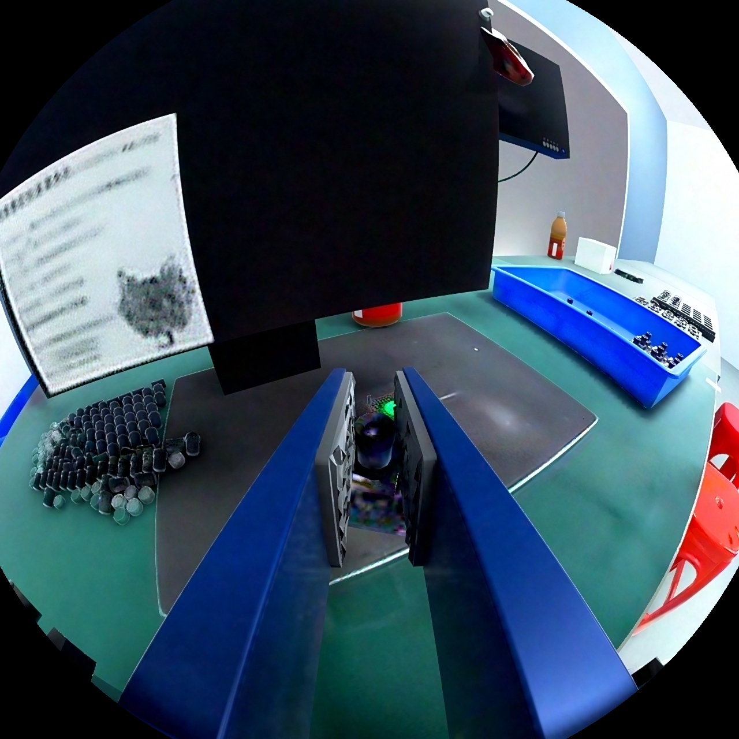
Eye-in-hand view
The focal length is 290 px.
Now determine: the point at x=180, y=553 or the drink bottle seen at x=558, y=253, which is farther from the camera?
The drink bottle seen at x=558, y=253

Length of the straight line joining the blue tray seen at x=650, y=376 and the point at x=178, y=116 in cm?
43.7 cm

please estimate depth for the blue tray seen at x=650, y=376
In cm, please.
21.8 cm

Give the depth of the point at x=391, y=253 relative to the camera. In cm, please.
13.3 cm

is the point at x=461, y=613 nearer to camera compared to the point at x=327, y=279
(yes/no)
Yes

